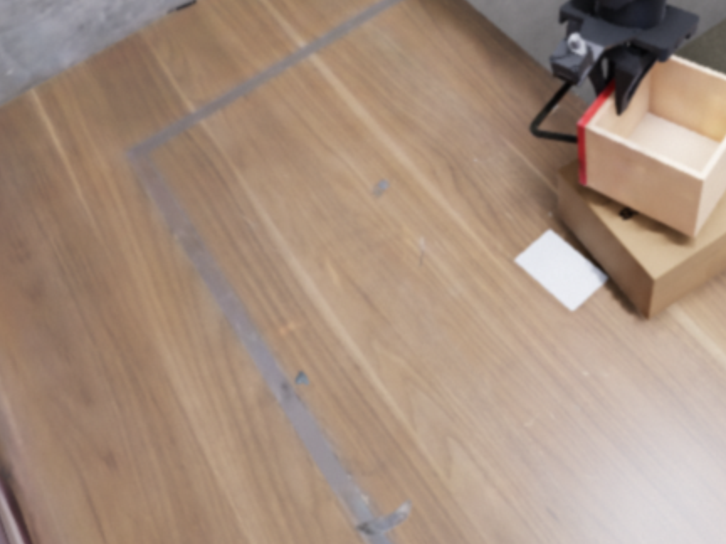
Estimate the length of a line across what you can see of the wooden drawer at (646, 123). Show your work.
True span ≈ 14.3 cm
Opposite edges: (610, 197), (679, 57)
Apparent span = √((679 - 610)² + (197 - 57)²) = 156 px
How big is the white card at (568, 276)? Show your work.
True span ≈ 8.6 cm
Opposite edges: (532, 243), (590, 295)
Apparent span = √((590 - 532)² + (295 - 243)²) = 78 px
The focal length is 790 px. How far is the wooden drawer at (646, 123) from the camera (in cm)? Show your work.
Distance = focal length · true span / apparent span = 790 · 14.3 / 156 = 72.4 cm
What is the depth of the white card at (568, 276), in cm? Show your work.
Distance = focal length · true span / apparent span = 790 · 8.6 / 78 = 87.1 cm
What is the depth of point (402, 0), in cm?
113.0
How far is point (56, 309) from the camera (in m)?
0.905
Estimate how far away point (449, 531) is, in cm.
70.4
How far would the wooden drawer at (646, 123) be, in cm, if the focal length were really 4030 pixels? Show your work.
Distance = focal length · true span / apparent span = 4030 · 14.3 / 156 = 369.4 cm
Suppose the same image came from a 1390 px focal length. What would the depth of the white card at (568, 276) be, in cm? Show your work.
Distance = focal length · true span / apparent span = 1390 · 8.6 / 78 = 153.3 cm
